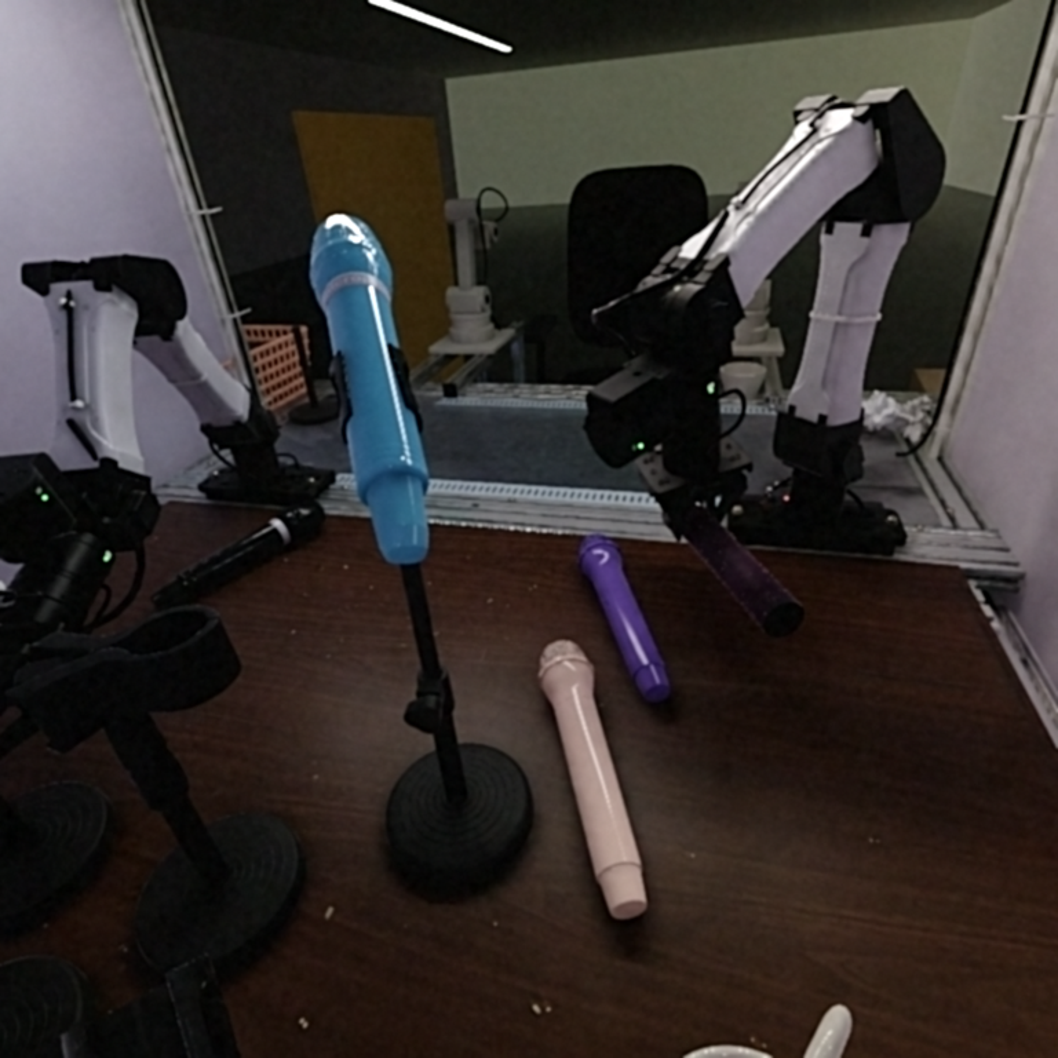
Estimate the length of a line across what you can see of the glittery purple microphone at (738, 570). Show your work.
Real span ≈ 3.7 cm
Edges: (724, 584), (753, 557)
Span in the image = √((753 − 724)² + (584 − 557)²) = 40 px
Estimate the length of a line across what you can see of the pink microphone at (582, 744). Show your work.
Real span ≈ 22.8 cm
Edges: (557, 640), (625, 918)
Span in the image = √((625 − 557)² + (918 − 640)²) = 286 px
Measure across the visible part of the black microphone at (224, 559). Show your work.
Real span ≈ 23.3 cm
Edges: (150, 600), (322, 508)
Span in the image = √((322 − 150)² + (600 − 508)²) = 195 px
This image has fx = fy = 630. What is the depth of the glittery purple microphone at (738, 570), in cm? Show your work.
Distance from the camera = focal length × real span / span in the image = 630 × 3.7 / 40 = 58.3 cm
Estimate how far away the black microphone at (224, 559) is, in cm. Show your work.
Distance from the camera = focal length × real span / span in the image = 630 × 23.3 / 195 = 75.3 cm
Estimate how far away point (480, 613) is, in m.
0.698
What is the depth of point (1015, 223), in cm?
77.3
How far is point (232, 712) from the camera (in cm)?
59.6
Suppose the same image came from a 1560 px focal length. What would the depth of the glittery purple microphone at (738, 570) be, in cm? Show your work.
Distance from the camera = focal length × real span / span in the image = 1560 × 3.7 / 40 = 144.3 cm
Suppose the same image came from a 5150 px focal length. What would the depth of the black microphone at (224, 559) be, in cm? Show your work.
Distance from the camera = focal length × real span / span in the image = 5150 × 23.3 / 195 = 615.4 cm
